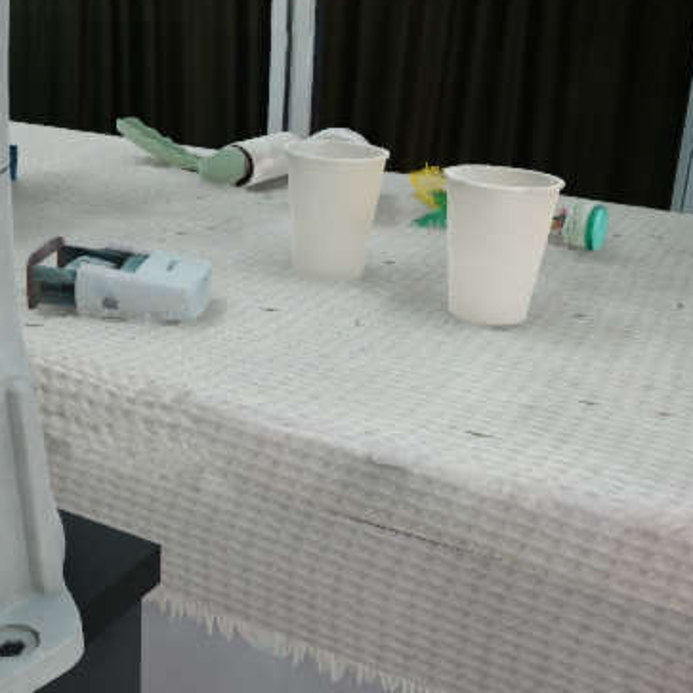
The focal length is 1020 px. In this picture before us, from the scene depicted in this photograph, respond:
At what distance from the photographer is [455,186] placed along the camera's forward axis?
0.625 meters

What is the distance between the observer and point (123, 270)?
61.9 centimetres

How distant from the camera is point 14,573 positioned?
0.313m

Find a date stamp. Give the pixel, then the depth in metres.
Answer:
[149, 272], 0.612 metres

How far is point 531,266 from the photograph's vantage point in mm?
637

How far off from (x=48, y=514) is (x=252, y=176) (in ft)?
2.249

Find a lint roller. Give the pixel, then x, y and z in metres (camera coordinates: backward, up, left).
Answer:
(258,161), at (-0.965, 0.178, 0.084)

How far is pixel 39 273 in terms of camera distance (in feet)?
1.998

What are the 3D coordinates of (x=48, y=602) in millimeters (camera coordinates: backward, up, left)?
(-319, -80, 93)

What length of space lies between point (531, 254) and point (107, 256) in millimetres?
271

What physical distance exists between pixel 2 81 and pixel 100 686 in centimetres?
21.8

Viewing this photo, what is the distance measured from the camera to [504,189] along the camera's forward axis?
1.979 ft

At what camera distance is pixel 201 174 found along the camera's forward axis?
988 millimetres

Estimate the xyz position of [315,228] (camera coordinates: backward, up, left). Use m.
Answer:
(-0.700, 0.082, 0.021)

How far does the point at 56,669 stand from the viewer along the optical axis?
302 mm
